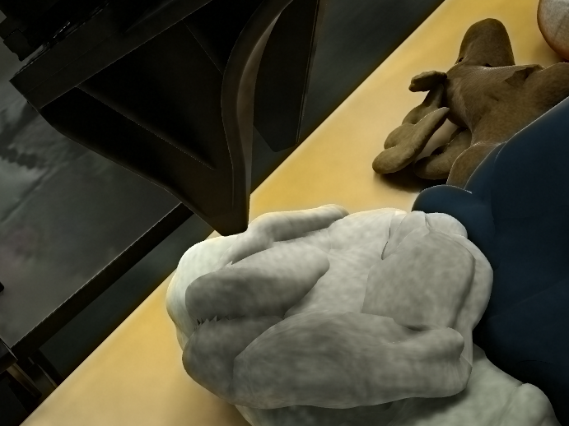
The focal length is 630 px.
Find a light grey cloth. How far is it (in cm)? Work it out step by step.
Location: (268, 344)
Opposite edges: (186, 307), (487, 304)
Apparent size = sqrt((487 - 186)^2 + (307 - 304)^2) = 301 px
Actual size ≈ 12.0 cm
Distance from the camera = focal length * actual size / apparent size = 630 * 12.0 / 301 = 25.1 cm
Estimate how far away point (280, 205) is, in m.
0.418
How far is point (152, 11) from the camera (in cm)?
13.8
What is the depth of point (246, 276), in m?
0.264
